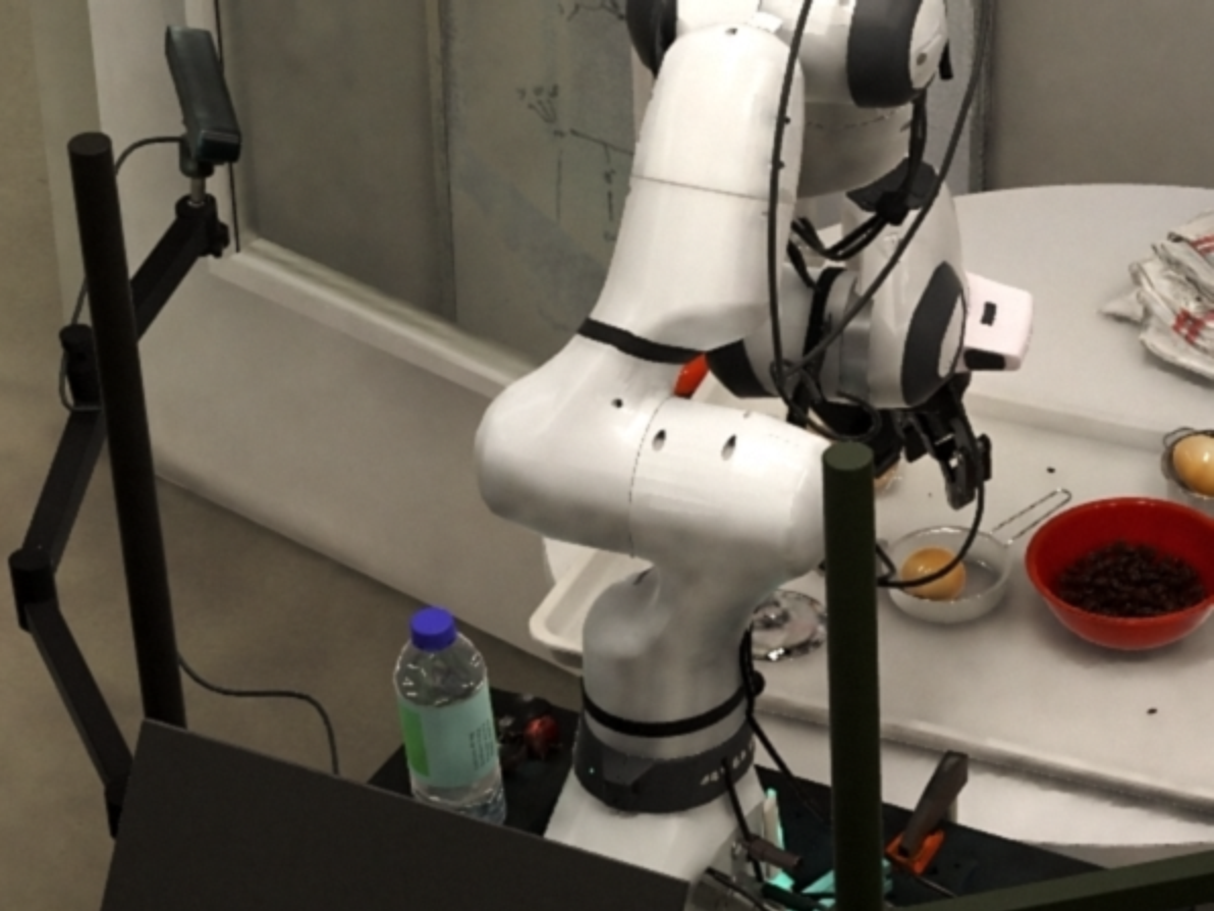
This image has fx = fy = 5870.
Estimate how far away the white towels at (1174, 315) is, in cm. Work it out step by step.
Real size ≈ 6.2 cm
Endpoints: (1150, 350), (1194, 287)
Size in pixels = √((1194 − 1150)² + (350 − 287)²) = 77 px
Depth = focal length × real size / size in pixels = 5870 × 6.2 / 77 = 472.6 cm
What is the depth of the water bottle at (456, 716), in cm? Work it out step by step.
Real size ≈ 6.5 cm
Endpoints: (401, 724), (492, 711)
Size in pixels = √((492 − 401)² + (724 − 711)²) = 92 px
Depth = focal length × real size / size in pixels = 5870 × 6.5 / 92 = 414.7 cm
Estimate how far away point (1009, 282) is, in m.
4.940
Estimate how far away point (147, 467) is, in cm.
378.0
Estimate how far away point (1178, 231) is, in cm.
484.8
